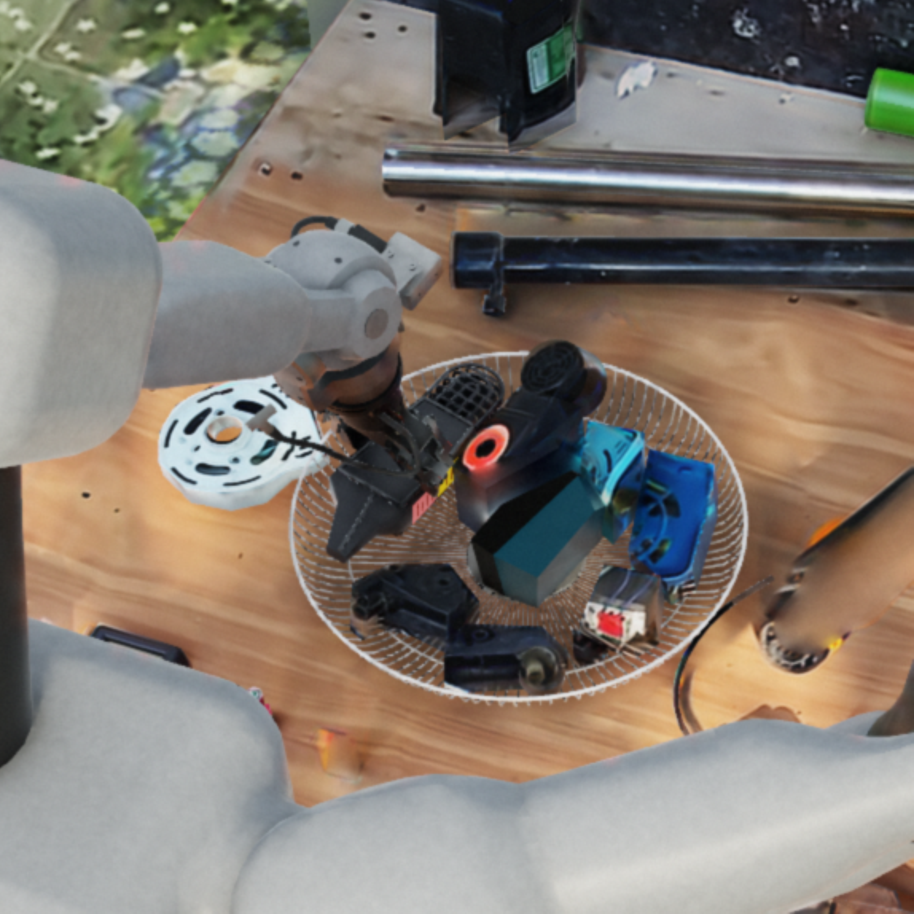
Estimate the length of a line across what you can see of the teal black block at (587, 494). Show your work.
True size ≈ 16.4 cm
Opposite edges: (490, 588), (644, 440)
Size in the image = sqrt((644 - 490)^2 + (588 - 440)^2) = 214 px
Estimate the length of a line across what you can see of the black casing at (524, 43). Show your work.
True size ≈ 11.8 cm
Opposite edges: (442, 39), (576, 46)
Size in the image = sqrt((576 - 442)^2 + (46 - 39)^2) = 134 px
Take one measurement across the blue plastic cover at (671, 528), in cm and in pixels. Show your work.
True size ≈ 6.1 cm
Opposite edges: (634, 521), (711, 537)
Size in the image = sqrt((711 - 634)^2 + (537 - 521)^2) = 79 px
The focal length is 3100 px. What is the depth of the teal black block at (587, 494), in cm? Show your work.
Distance from the camera = focal length * true size / size in the image = 3100 * 16.4 / 214 = 237.6 cm
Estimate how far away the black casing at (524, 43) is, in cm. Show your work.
Distance from the camera = focal length * true size / size in the image = 3100 * 11.8 / 134 = 273.0 cm
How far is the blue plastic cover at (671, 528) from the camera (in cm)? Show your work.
Distance from the camera = focal length * true size / size in the image = 3100 * 6.1 / 79 = 239.4 cm
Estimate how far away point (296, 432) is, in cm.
250.2
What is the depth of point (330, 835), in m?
1.405
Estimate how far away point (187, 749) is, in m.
1.448
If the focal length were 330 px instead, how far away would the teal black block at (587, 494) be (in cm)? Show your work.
Distance from the camera = focal length * true size / size in the image = 330 * 16.4 / 214 = 25.3 cm
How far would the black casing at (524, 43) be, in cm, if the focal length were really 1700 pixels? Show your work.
Distance from the camera = focal length * true size / size in the image = 1700 * 11.8 / 134 = 149.7 cm
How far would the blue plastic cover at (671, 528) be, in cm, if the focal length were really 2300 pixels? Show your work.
Distance from the camera = focal length * true size / size in the image = 2300 * 6.1 / 79 = 177.6 cm
